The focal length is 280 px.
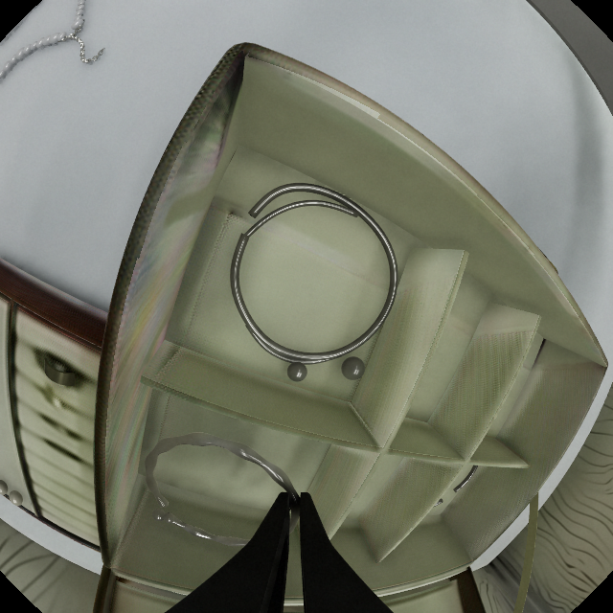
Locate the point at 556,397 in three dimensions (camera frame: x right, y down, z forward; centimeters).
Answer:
(16.8, 6.1, 12.7)

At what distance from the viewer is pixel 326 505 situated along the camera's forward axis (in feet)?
0.360

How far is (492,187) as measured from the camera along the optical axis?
12.4 cm

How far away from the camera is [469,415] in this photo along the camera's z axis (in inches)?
4.50

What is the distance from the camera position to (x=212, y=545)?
0.303ft

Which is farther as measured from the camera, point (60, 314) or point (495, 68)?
point (495, 68)

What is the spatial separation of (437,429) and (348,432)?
0.226ft

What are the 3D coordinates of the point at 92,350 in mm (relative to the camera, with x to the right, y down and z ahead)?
(-77, 16, 79)

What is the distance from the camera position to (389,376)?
0.104m

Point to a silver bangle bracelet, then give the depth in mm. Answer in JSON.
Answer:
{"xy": [151, 464], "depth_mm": 81}

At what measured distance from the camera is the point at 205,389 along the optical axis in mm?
83

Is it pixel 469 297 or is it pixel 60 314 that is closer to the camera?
pixel 60 314

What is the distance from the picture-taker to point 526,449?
0.132 meters

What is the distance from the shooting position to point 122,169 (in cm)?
8.9

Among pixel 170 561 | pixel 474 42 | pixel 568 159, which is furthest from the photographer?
pixel 568 159

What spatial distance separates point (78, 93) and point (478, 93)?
220 millimetres

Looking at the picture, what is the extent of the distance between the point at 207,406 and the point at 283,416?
26 millimetres

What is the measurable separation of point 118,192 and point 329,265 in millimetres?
95
